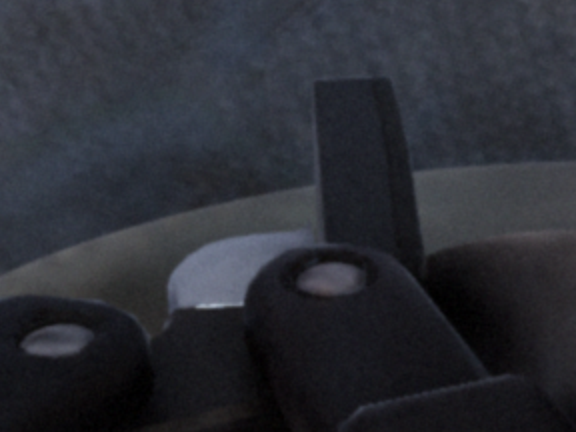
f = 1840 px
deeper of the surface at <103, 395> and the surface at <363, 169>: The surface at <363, 169>
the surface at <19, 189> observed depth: 333 mm
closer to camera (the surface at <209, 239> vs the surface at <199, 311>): The surface at <199, 311>
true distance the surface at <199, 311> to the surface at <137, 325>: 13 mm
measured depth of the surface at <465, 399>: 102 mm
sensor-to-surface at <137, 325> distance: 120 mm
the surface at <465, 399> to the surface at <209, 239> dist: 125 mm
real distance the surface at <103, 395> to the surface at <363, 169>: 40 mm
